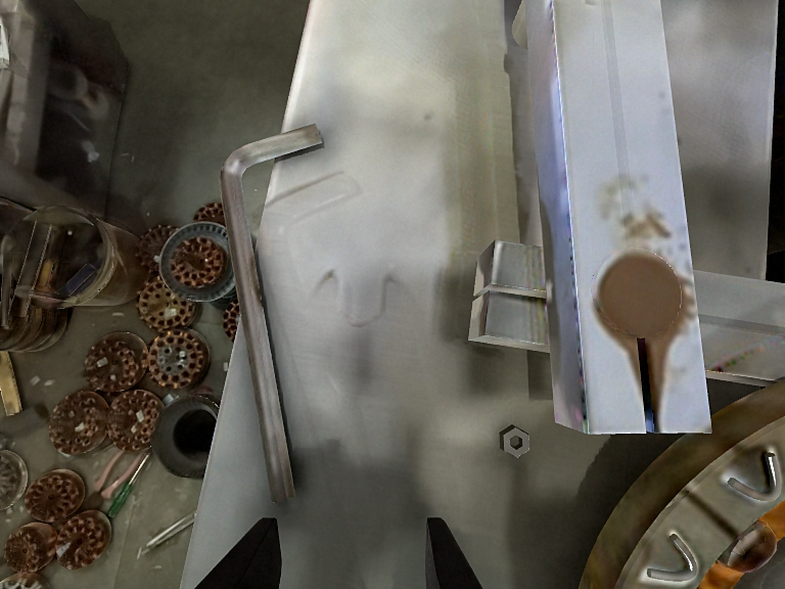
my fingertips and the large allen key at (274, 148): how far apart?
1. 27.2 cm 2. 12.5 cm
2. 12.5 cm

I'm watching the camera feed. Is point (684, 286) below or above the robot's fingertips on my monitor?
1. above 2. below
1. above

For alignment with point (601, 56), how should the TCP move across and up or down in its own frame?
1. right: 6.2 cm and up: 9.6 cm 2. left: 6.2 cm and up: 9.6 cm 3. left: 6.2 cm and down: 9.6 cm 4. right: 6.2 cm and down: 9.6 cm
1. right: 6.2 cm and up: 9.6 cm

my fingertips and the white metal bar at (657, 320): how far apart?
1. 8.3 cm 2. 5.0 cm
1. 8.3 cm

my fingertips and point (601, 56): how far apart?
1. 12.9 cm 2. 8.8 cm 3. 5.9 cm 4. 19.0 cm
1. 12.9 cm

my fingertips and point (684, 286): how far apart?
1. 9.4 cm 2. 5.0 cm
1. 9.4 cm

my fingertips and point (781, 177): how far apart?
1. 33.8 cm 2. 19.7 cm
2. 19.7 cm

